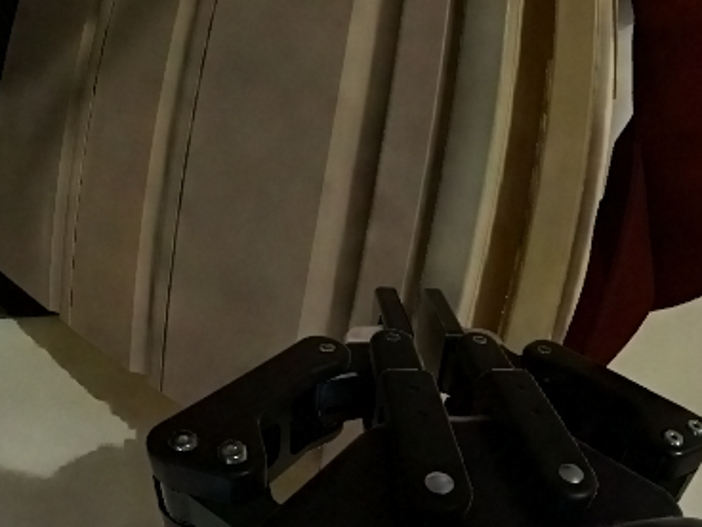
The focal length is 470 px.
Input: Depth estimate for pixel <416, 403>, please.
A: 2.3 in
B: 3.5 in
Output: B
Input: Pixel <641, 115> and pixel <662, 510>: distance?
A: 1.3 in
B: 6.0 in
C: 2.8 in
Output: B
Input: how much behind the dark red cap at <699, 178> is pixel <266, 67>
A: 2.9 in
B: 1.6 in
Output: A
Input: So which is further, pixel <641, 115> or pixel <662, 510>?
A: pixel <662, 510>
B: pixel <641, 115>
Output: B
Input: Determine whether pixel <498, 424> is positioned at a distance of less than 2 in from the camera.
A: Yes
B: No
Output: B
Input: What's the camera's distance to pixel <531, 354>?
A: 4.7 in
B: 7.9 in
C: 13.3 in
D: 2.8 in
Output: A
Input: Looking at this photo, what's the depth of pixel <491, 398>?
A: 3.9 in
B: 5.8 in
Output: A
